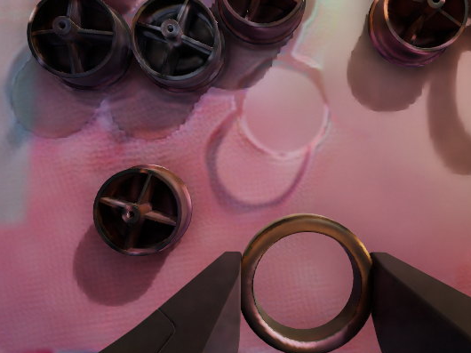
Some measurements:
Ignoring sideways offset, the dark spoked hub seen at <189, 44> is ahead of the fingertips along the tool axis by four centimetres.
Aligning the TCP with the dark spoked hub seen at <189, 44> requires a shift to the left.
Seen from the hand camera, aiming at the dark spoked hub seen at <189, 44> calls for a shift up.
